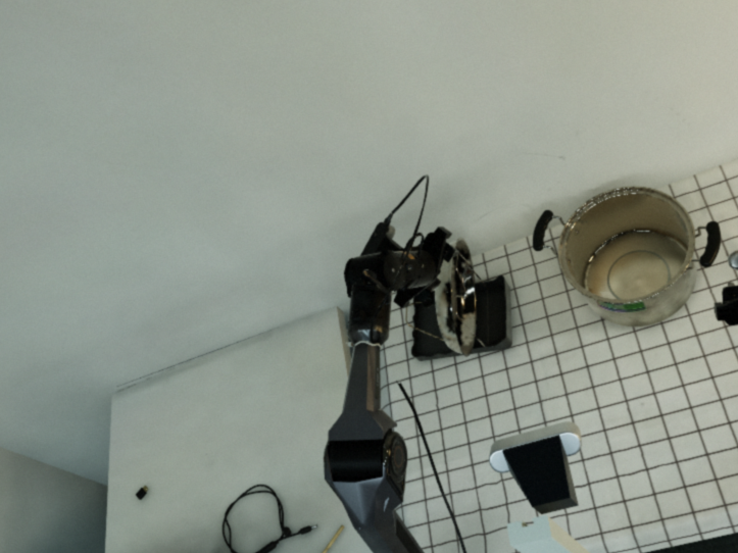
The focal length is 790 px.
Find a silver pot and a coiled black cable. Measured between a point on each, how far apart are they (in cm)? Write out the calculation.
Silver pot: at (653, 231), depth ≈ 146.0 cm
Coiled black cable: at (273, 544), depth ≈ 145.8 cm
Difference in the image plane ≈ 90.8 cm
Depth difference = 146.0 − 145.8 = 0.2 cm
Straight-line distance = √(difference in the image plane² + depth difference²) = √(90.8² + 0.2²) = 90.8 cm
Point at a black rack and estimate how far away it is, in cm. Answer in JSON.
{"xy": [498, 324], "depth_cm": 149.9}
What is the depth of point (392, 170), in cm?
136.5
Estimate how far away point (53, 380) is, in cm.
178.3
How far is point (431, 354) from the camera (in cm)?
152.8
